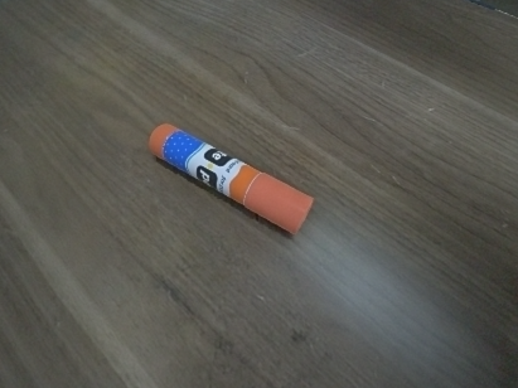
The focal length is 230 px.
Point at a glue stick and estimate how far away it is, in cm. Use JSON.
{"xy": [199, 156], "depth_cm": 14.4}
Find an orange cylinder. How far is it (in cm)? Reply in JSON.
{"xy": [287, 200], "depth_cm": 13.0}
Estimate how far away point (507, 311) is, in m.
0.127
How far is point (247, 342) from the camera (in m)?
0.129
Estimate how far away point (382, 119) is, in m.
0.174
